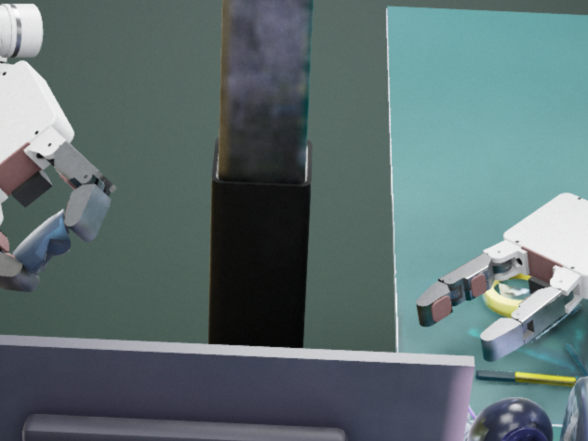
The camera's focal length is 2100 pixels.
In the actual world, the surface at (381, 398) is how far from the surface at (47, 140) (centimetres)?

I get 53 cm.

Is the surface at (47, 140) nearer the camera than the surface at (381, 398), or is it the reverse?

That would be the surface at (381, 398).

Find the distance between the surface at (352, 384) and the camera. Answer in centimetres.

Its depth is about 199 cm.

